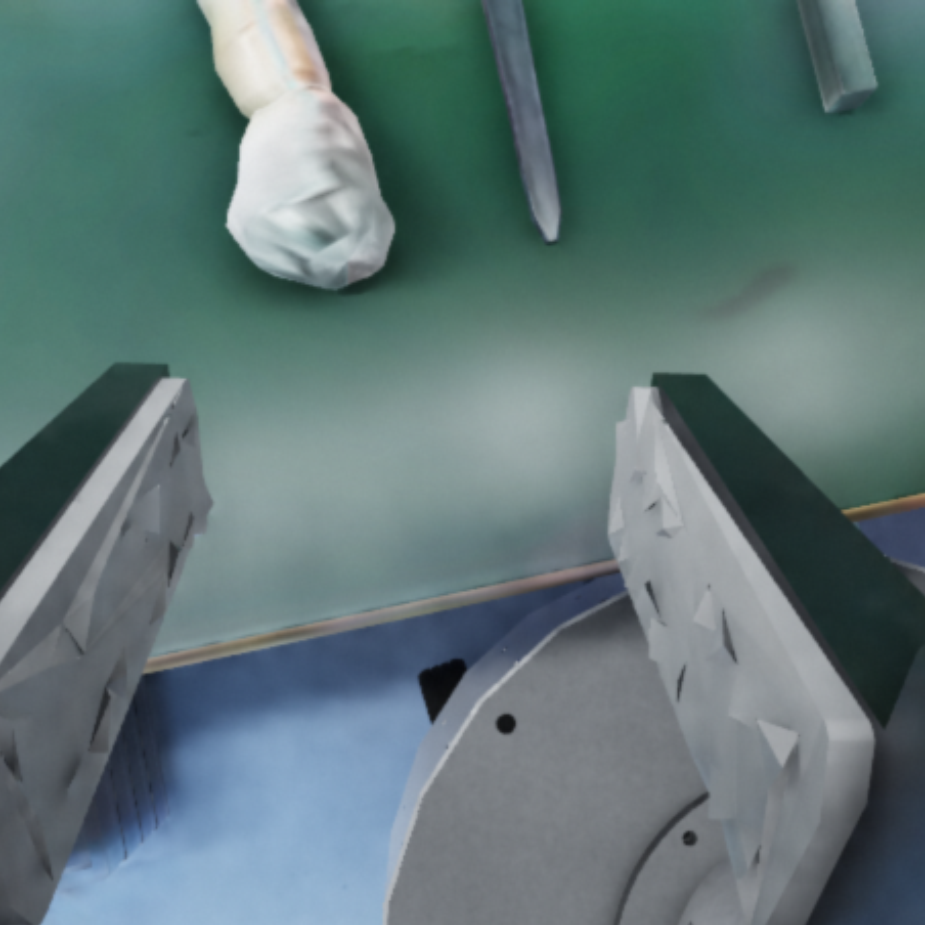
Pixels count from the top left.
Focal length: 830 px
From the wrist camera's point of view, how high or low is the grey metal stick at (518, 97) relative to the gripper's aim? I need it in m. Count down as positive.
-0.023
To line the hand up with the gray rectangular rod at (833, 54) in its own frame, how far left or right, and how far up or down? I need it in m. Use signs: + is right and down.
0.058, -0.029
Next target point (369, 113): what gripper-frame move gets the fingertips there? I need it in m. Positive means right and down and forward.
-0.007, -0.021, 0.069
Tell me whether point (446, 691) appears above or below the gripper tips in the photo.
below
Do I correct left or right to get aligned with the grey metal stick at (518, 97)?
right
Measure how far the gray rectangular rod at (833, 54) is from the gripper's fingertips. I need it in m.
0.093
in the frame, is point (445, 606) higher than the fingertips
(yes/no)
no
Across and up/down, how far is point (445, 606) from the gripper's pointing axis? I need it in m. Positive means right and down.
0.004, 0.038
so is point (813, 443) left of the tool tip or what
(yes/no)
no
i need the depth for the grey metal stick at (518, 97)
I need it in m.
0.118
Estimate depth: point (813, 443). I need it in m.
0.116
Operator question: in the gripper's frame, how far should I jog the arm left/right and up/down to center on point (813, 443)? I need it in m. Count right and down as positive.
0.056, 0.018
